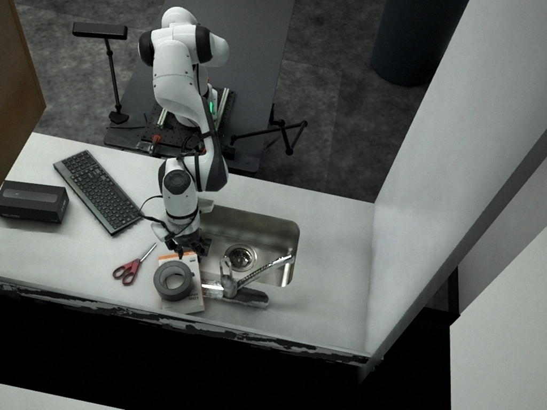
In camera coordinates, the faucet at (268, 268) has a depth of 1.72 m.
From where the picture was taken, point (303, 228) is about 1.96 m away.
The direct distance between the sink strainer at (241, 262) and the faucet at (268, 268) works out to 0.36 m.
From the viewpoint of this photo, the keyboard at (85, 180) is 1.95 m away.
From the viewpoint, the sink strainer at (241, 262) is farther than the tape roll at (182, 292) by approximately 0.39 m.
